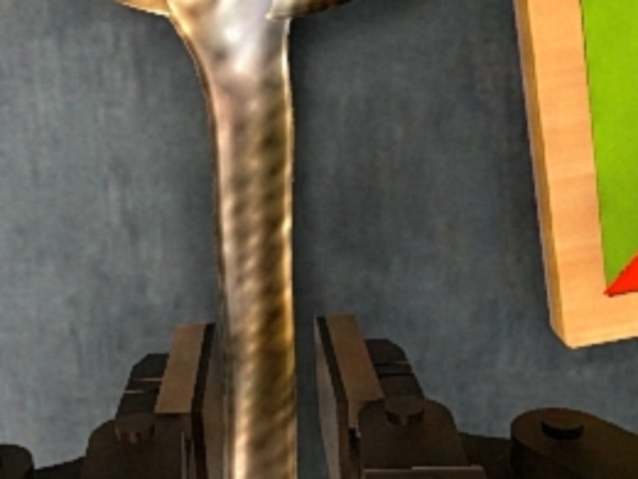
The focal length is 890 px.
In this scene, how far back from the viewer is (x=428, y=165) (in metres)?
0.168

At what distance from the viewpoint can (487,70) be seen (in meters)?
0.164

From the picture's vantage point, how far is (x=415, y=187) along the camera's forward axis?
169 mm

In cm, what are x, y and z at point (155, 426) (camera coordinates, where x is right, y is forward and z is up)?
(-2.1, 11.4, -2.4)

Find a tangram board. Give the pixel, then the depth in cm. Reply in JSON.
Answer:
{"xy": [582, 268], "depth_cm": 16.7}

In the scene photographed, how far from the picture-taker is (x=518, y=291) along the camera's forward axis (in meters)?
0.177

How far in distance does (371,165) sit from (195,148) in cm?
3.3

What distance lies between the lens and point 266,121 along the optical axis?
14.3 cm

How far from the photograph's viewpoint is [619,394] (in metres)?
0.185

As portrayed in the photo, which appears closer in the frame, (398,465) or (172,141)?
(398,465)

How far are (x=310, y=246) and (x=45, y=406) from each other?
0.063 meters

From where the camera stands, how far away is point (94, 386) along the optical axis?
177mm

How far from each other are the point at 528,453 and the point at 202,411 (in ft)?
0.140

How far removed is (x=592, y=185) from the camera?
16.2 centimetres

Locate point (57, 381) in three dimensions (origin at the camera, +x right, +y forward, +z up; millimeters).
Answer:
(-53, 176, -29)

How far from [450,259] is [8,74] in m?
0.090

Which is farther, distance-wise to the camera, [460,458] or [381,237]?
[381,237]

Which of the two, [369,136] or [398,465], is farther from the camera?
[369,136]
